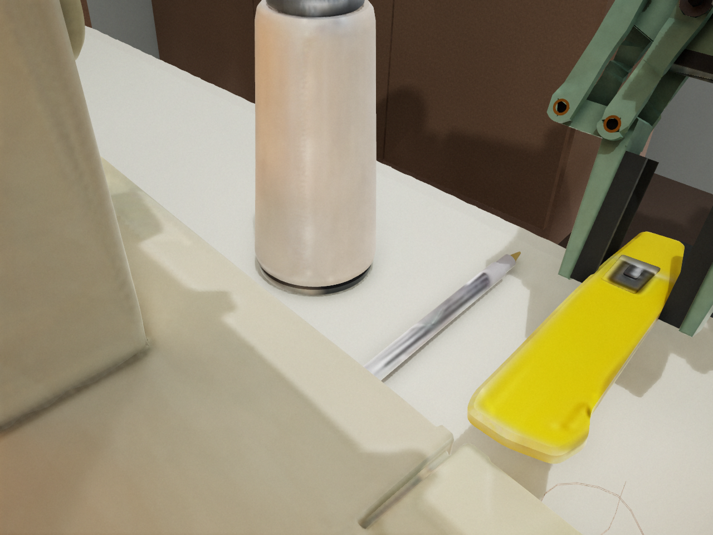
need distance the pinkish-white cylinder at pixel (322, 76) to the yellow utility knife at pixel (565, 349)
12.7 centimeters
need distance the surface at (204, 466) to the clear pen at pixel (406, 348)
14.2 centimeters
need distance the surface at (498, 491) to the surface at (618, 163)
14.5 centimeters
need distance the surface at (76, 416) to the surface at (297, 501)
5.4 centimeters
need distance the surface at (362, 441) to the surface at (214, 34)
197.2 centimeters
